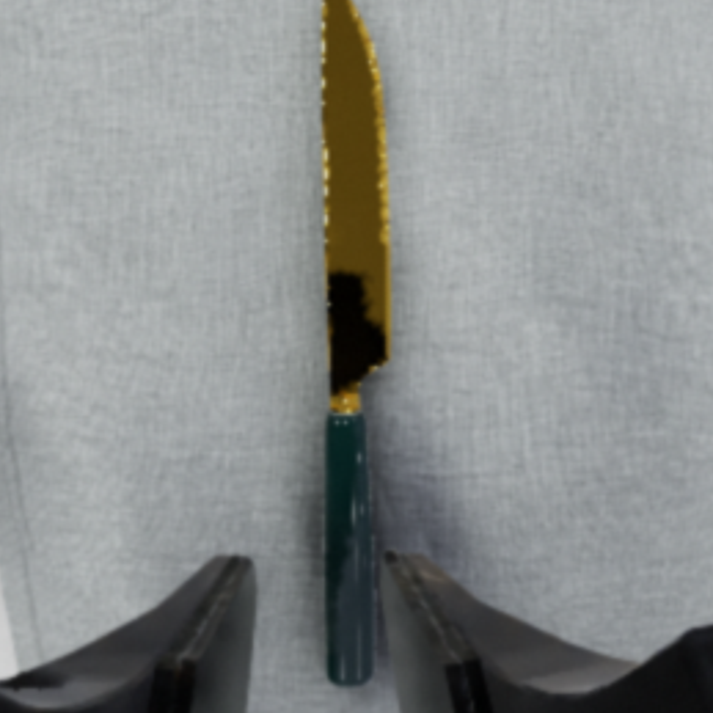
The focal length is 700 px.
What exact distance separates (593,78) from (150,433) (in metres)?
0.154

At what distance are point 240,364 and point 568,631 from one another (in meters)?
0.131

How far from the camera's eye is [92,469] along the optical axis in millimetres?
187

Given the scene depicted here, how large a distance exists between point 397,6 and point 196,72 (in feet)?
0.179

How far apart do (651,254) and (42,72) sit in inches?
6.79

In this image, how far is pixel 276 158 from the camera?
172 mm

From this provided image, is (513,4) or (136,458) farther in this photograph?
(136,458)

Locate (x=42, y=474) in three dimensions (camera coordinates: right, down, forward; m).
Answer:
(-0.090, 0.035, 0.187)

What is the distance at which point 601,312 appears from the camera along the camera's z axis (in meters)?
0.184

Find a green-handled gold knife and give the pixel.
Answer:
[362, 169]

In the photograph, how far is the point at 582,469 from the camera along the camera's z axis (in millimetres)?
193

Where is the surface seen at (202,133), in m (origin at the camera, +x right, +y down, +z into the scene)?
(-0.039, -0.057, 0.170)

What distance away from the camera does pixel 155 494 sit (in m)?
0.189

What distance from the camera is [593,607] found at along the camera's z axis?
0.204 meters

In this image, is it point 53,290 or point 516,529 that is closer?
point 53,290

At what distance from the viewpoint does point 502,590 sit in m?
0.200

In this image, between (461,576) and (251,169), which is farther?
(461,576)

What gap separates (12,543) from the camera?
0.623 ft
